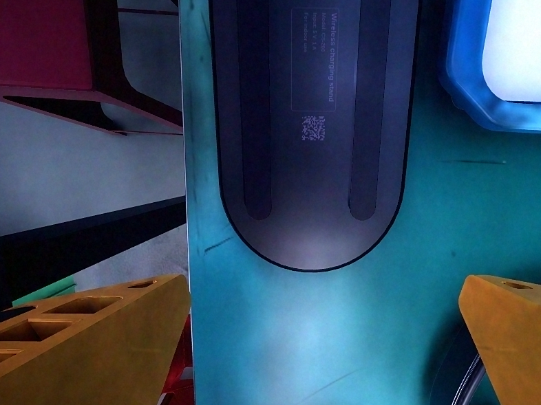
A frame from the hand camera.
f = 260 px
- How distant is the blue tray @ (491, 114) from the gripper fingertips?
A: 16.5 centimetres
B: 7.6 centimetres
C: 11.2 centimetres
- C
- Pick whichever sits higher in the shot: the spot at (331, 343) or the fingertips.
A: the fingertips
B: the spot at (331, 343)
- A
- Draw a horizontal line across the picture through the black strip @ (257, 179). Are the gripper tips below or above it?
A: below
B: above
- A
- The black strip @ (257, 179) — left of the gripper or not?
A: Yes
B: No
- A
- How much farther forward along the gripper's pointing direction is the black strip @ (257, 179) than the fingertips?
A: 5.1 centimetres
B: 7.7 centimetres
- A
